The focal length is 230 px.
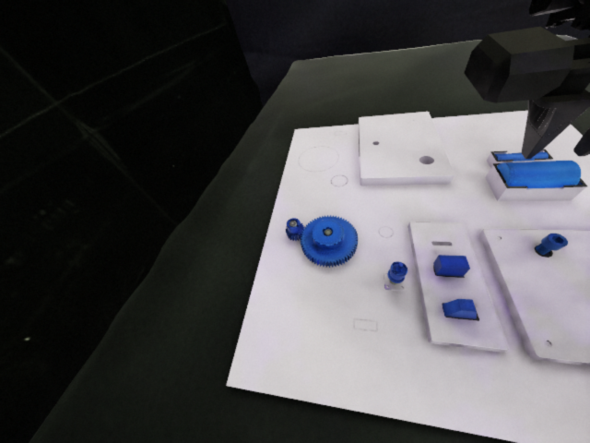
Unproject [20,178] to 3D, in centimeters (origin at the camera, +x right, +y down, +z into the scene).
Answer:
(-56.0, -8.8, 46.2)

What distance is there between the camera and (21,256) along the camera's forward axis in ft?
1.529

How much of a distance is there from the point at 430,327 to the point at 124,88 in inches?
35.68

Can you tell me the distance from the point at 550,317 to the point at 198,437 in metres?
0.283

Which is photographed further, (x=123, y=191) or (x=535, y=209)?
(x=123, y=191)

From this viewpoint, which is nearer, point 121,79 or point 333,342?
point 333,342

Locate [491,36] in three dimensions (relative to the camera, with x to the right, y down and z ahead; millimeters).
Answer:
(149, -140, 171)

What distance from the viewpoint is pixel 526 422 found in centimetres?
14.6

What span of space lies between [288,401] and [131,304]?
0.195m

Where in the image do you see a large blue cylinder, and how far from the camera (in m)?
(543, 172), 0.226 m

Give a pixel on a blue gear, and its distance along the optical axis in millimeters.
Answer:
(290, 231), 254 millimeters

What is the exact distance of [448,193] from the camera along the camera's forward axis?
0.267 meters

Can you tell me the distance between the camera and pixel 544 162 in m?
0.230

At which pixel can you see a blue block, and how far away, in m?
[463, 305], 0.170 m

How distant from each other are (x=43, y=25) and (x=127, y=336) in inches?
28.93

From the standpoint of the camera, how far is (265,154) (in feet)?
1.305

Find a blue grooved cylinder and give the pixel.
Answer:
[399, 273]

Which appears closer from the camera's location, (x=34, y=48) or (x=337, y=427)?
(x=337, y=427)

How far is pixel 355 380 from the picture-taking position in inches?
6.85

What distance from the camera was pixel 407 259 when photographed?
0.226 metres

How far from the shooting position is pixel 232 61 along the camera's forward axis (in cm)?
101.7
